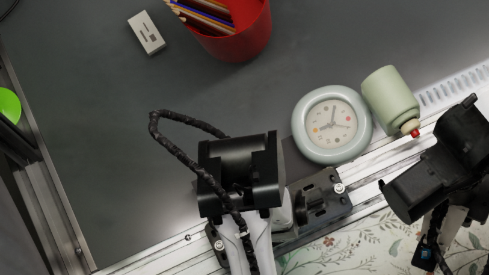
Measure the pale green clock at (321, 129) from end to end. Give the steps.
Physical span ≈ 11.3 cm
Edges: (293, 138), (371, 113)
Span in the image = √((371 − 293)² + (138 − 113)²) = 82 px
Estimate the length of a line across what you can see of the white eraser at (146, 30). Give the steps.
Physical span ≈ 6.2 cm
Edges: (136, 15), (158, 50)
Span in the image = √((158 − 136)² + (50 − 15)²) = 41 px
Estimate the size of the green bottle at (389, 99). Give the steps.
Physical span ≈ 10.5 cm
Edges: (372, 73), (415, 138)
Span in the image = √((415 − 372)² + (138 − 73)²) = 78 px
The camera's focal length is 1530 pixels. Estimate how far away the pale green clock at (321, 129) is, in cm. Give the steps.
Distance from the camera = focal length × physical span ÷ span in the image = 1530 × 11.3 ÷ 82 = 210.8 cm
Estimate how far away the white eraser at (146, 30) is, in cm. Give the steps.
Distance from the camera = focal length × physical span ÷ span in the image = 1530 × 6.2 ÷ 41 = 231.4 cm
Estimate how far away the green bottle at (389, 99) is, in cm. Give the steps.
Distance from the camera = focal length × physical span ÷ span in the image = 1530 × 10.5 ÷ 78 = 206.0 cm
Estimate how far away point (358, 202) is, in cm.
212.9
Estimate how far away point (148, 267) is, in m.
2.136
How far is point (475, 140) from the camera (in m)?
1.752
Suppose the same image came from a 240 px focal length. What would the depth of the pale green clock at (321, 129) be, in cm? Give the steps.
Distance from the camera = focal length × physical span ÷ span in the image = 240 × 11.3 ÷ 82 = 33.1 cm
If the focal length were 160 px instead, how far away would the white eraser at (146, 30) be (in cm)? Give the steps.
Distance from the camera = focal length × physical span ÷ span in the image = 160 × 6.2 ÷ 41 = 24.2 cm
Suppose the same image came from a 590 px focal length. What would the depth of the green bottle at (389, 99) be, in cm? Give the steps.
Distance from the camera = focal length × physical span ÷ span in the image = 590 × 10.5 ÷ 78 = 79.4 cm
